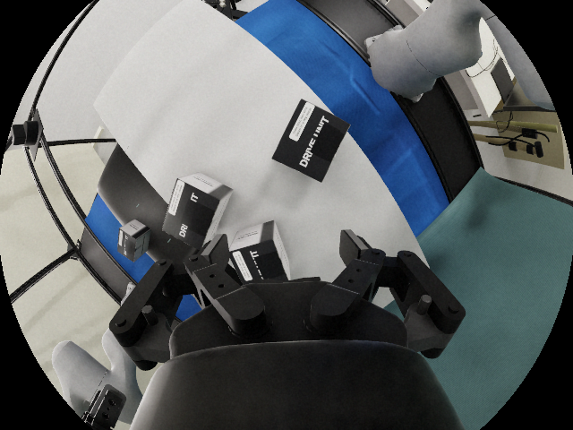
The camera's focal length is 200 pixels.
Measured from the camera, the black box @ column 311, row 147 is 16 cm away.
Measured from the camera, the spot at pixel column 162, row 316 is 6 cm away.
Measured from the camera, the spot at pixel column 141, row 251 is 32 cm away.
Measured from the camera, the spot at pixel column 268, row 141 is 20 cm away.
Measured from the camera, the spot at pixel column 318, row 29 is 29 cm away.
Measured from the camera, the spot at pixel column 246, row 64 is 17 cm away.
